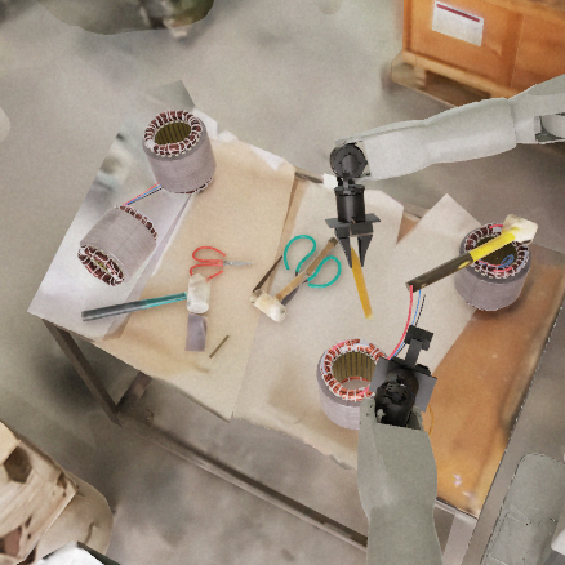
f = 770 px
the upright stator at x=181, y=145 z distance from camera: 1.82 metres
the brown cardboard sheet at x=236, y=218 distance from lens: 1.91 metres
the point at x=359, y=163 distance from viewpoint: 1.51 metres
